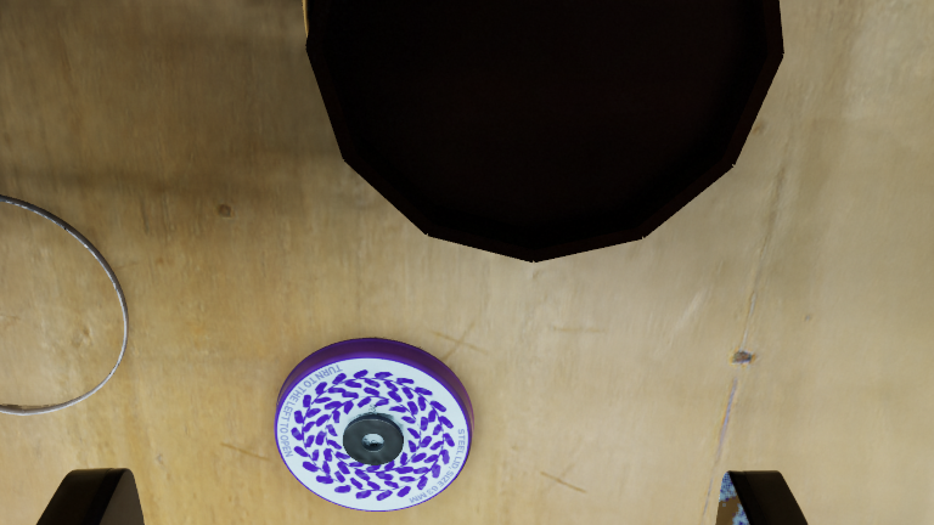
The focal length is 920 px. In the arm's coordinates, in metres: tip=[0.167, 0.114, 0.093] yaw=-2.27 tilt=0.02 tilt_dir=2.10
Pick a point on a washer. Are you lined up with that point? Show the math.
Washer: pixel (353, 450)
Going straight down, the gripper lands at: (450, 123)
Error right in the image: about -0.033 m
Error up in the image: about -0.108 m
Image right, in the arm's axes = (cos(yaw), sin(yaw)) = (cos(-2.27), sin(-2.27)) = (-0.644, -0.765)
Image up, in the arm's axes = (-sin(yaw), cos(yaw)) = (0.765, -0.644)
Move = error right * image right + error up * image up = -0.033 * (-0.644, -0.765) + (-0.108) * (0.765, -0.644) = (-0.061, 0.095) m
Goal = tip + move = (0.167, 0.114) + (-0.061, 0.095) = (0.106, 0.209) m
Distance to move = sqrt((-0.061)^2 + 0.095^2) = 0.113 m
Lined up (within 0.02 m)? 0.113 >= 0.02, so no
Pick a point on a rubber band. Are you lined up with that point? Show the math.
Rubber band: pixel (82, 240)
Going straight down, the gripper lands at: (450, 123)
Error right in the image: about -0.112 m
Error up in the image: about -0.036 m
Image right, in the arm's axes = (cos(yaw), sin(yaw)) = (cos(-2.27), sin(-2.27)) = (-0.644, -0.765)
Image up, in the arm's axes = (-sin(yaw), cos(yaw)) = (0.765, -0.644)
Move = error right * image right + error up * image up = -0.112 * (-0.644, -0.765) + (-0.036) * (0.765, -0.644) = (0.045, 0.109) m
Goal = tip + move = (0.167, 0.114) + (0.045, 0.109) = (0.212, 0.223) m
Distance to move = sqrt(0.045^2 + 0.109^2) = 0.118 m
Lined up (within 0.02 m)? 0.118 >= 0.02, so no
